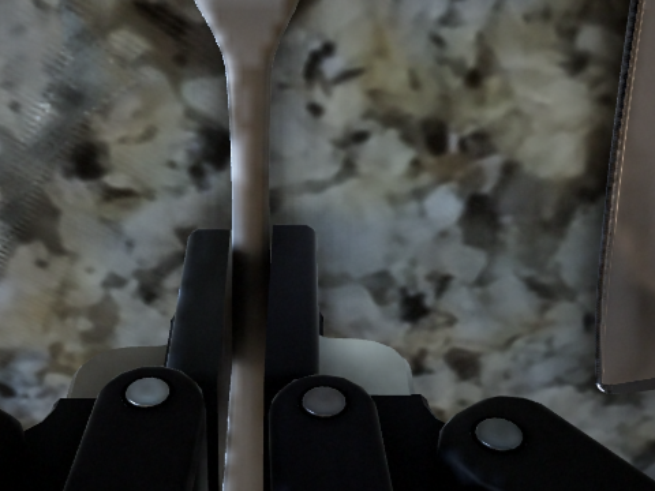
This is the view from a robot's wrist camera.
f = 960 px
3D distance between the point at [569, 105] and the point at [79, 349]: 9.0cm
distance camera to the point at [79, 349]: 16.4cm
the point at [635, 454] or the point at [581, 220] in front: The point at [581, 220]
deeper of the point at [569, 105] and the point at [328, 349]: The point at [569, 105]
camera depth of the point at [639, 79]: 13.7cm
the point at [213, 75] depth from viewpoint: 13.9cm
dist the point at [581, 220] to the point at [213, 75]: 6.3cm
